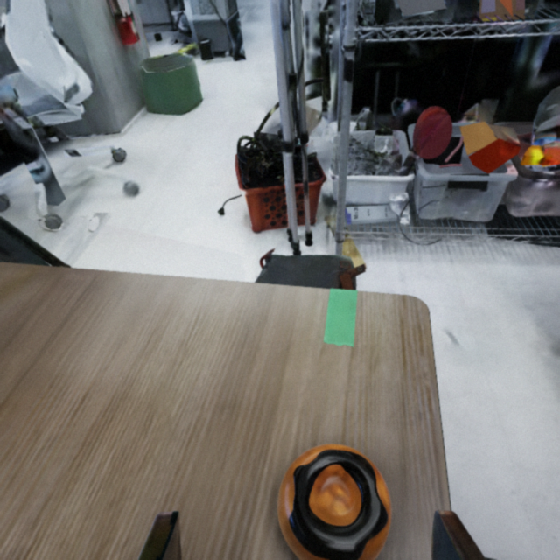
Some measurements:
**Question:** What is the distance between the camera and the spot at pixel (228, 290), in inches? Answer in a sentence.
**Answer:** It's about 14.0 in away.

**Question:** Please report the left/right offset of the spot at pixel (353, 551) from the gripper. (Unit: inches) Tell me briefly.
**Answer:** Approximately 1.0 in right.

**Question:** how much distance between gripper fingers and the spot at pixel (40, 262)
(Unit: inches) Answer in a sentence.
**Answer:** Distance is 16.3 in.

**Question:** Operator check: the spot at pixel (228, 290) left or right of TCP? Tell me briefly.
**Answer:** My answer: left.

**Question:** If the hand keeps moving straight where it points, how far until the fingertips are level with the spot at pixel (353, 551), in inches? Tell me briefly.
**Answer:** 1.3 in in the pointing direction.

